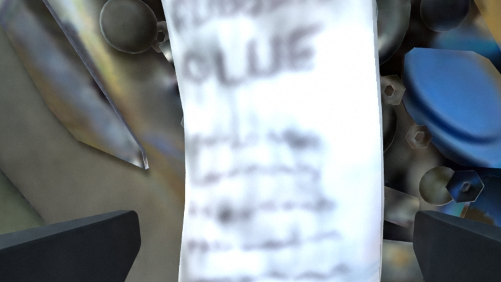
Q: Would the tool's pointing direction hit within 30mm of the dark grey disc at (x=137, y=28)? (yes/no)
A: no
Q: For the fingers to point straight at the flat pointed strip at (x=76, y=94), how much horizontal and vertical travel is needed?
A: Move the gripper 65mm left and 34mm up.
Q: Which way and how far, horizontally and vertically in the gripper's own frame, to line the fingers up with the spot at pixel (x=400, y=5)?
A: The gripper should go 36mm right and 60mm up.
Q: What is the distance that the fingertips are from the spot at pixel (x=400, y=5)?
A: Estimated at 76mm.
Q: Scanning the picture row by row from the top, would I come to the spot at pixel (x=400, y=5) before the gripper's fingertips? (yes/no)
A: Yes.
